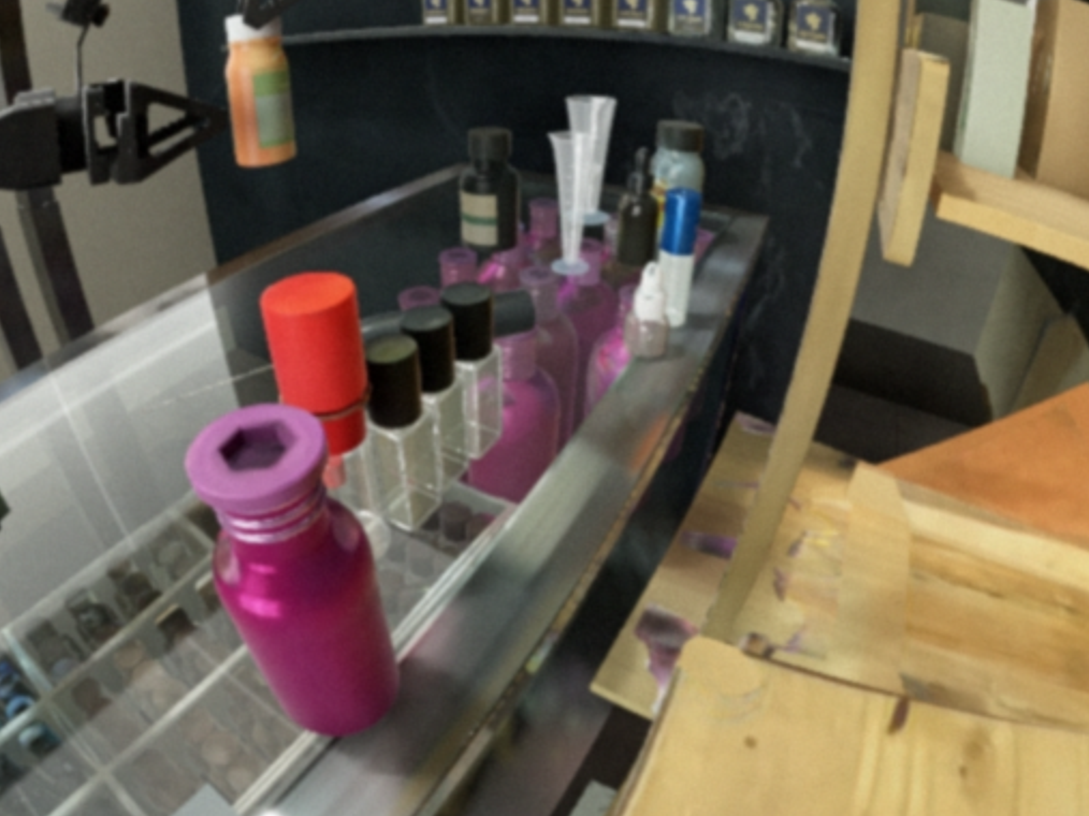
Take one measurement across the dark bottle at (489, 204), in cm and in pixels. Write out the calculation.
Physical size ≈ 8.1 cm
Endpoints: (489, 161), (489, 253)
Size in the image = 253 - 161 = 92 px
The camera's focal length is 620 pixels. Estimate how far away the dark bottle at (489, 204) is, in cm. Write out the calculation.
Distance from the camera = focal length * physical size / size in the image = 620 * 8.1 / 92 = 54.6 cm
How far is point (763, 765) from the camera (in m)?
0.206
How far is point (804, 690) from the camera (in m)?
0.234
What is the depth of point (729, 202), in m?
1.007
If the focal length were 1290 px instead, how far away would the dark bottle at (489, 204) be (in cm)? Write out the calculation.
Distance from the camera = focal length * physical size / size in the image = 1290 * 8.1 / 92 = 113.6 cm
